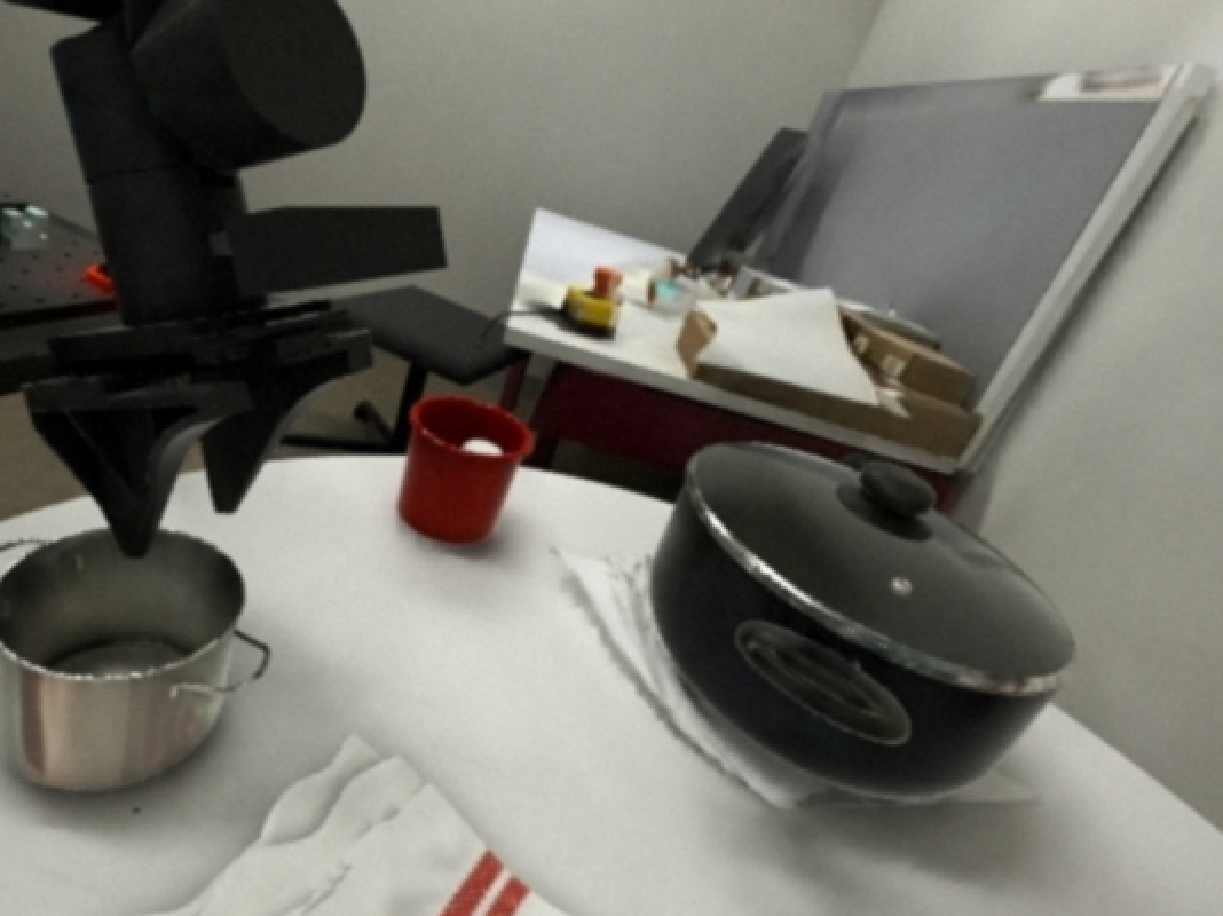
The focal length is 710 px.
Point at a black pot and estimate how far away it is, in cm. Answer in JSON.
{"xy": [903, 722], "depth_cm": 30.4}
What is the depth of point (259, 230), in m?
0.218
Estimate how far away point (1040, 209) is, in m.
1.150
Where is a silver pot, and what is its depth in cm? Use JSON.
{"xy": [67, 660], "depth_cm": 34.0}
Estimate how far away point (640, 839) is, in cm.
34.8
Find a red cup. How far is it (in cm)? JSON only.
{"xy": [466, 482], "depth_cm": 49.1}
